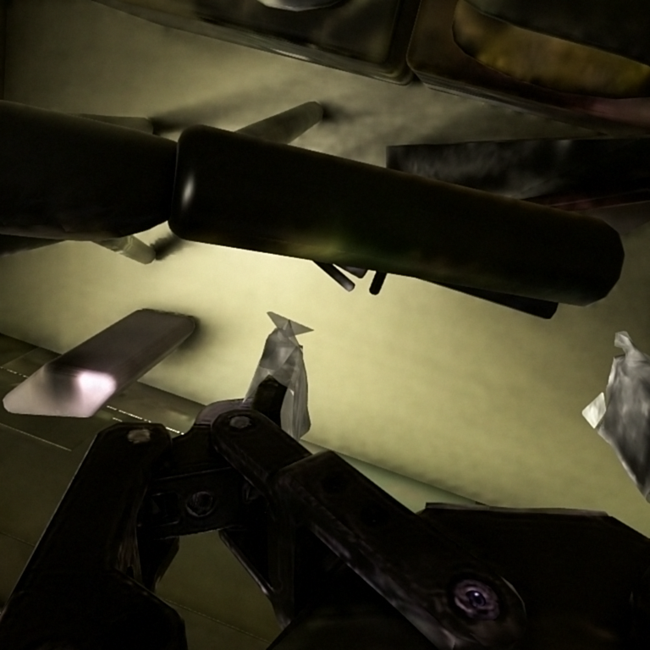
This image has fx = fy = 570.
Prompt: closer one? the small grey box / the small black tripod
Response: small black tripod

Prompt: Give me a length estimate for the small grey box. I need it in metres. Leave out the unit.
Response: 0.091

